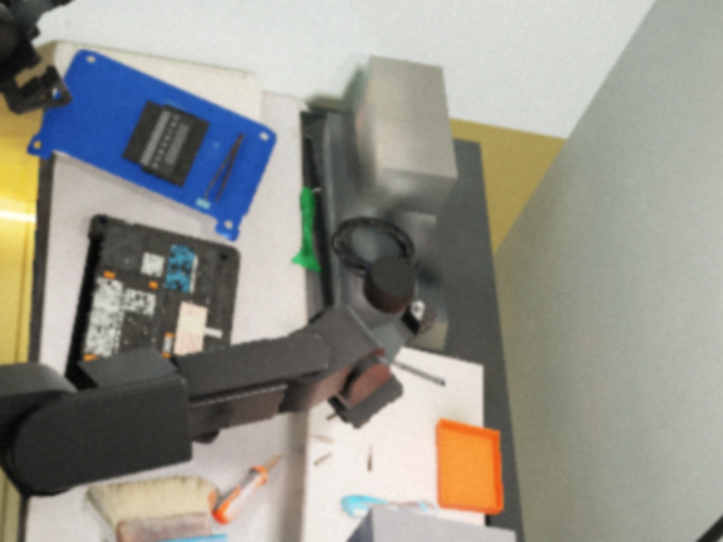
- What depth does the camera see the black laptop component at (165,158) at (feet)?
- ~6.8 feet
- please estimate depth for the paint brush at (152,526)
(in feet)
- ~5.9 feet
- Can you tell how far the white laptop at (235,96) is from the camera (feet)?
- ~7.2 feet
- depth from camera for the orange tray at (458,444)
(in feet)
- ~6.3 feet
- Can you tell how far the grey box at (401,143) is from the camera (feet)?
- ~6.8 feet
